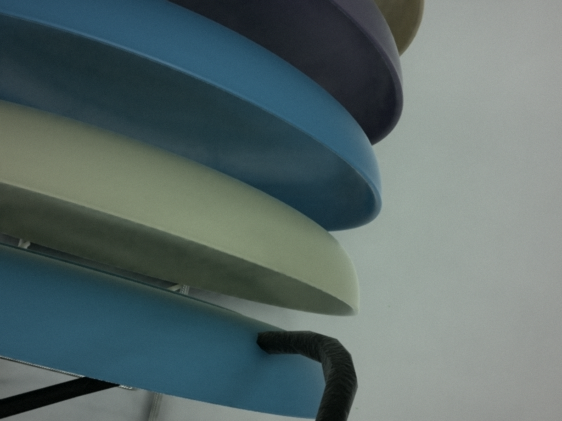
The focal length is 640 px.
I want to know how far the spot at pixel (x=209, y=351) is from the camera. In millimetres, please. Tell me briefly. 154 mm from the camera.
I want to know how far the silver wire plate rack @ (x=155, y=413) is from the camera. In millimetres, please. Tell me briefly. 324 mm from the camera.
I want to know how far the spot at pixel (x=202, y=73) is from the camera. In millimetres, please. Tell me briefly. 147 mm from the camera.
